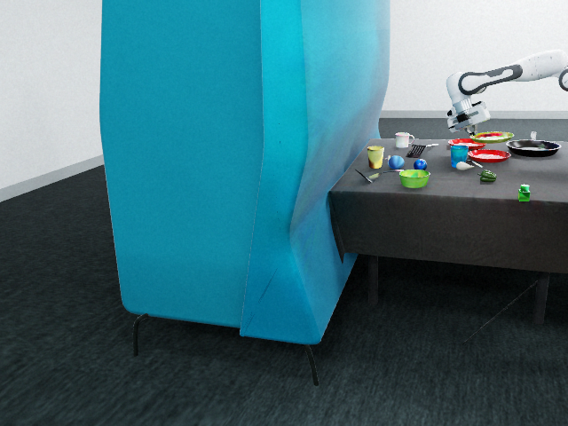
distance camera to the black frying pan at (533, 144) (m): 2.48
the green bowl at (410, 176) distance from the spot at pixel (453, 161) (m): 0.29
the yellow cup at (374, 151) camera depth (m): 2.25
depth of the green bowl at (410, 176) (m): 2.05
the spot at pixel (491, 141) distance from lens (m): 2.23
